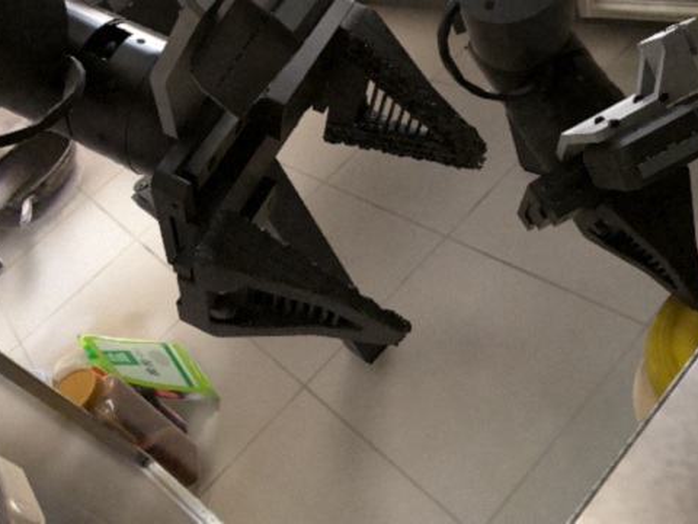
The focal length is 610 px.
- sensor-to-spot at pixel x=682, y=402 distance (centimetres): 22
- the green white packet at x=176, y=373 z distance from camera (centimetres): 86
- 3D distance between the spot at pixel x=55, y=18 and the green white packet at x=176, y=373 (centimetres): 71
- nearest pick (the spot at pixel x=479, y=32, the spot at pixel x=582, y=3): spot at pixel x=479, y=32
